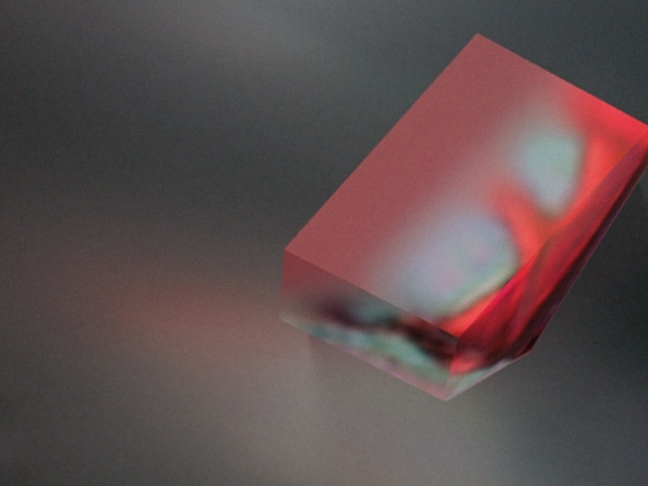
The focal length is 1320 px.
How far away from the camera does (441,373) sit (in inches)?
27.41

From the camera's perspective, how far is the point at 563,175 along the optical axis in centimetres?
65.6

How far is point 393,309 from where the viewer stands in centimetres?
66.6

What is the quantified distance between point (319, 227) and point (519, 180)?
10.2 cm

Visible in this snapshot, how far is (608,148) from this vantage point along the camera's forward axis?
65.5 cm

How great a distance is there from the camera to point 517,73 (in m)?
0.646

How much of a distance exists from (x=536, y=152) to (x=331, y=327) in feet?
0.465

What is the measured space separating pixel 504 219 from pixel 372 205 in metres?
0.067

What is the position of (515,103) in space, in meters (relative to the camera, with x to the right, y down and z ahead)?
(0.094, -0.069, 0.648)

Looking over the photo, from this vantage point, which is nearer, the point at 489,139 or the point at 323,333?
the point at 489,139

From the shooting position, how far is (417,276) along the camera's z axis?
66.1cm

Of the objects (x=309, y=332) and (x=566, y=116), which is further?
(x=309, y=332)

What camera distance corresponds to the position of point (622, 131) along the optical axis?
2.146ft

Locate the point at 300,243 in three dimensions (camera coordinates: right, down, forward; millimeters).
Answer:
(-12, 0, 655)

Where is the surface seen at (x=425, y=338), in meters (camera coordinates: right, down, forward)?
(0.052, 0.049, 0.677)

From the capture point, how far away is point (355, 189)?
0.651 m

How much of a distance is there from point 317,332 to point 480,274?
0.096 metres

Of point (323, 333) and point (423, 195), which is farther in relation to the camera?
point (323, 333)

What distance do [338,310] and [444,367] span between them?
0.211 ft

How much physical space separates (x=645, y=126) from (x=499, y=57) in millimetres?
82

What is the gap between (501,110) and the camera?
64.9 cm
